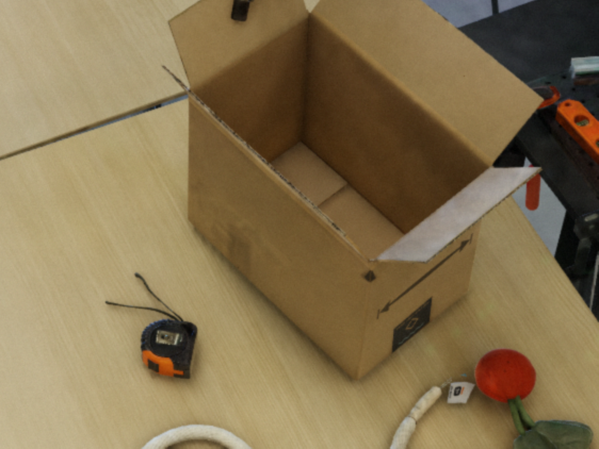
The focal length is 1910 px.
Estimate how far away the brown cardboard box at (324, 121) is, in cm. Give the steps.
True size: about 47.7 cm
Opposite edges: (197, 1), (473, 262)
Size in the image = sqrt((473 - 197)^2 + (262 - 1)^2) = 380 px
Depth = focal length * true size / size in the image = 1910 * 47.7 / 380 = 239.8 cm
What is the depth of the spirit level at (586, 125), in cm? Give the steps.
True size: about 4.3 cm
Opposite edges: (573, 138), (595, 118)
Size in the image = sqrt((595 - 573)^2 + (138 - 118)^2) = 30 px
Depth = focal length * true size / size in the image = 1910 * 4.3 / 30 = 273.8 cm
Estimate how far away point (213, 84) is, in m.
2.366
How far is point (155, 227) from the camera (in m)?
2.558
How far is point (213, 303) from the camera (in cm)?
248.0
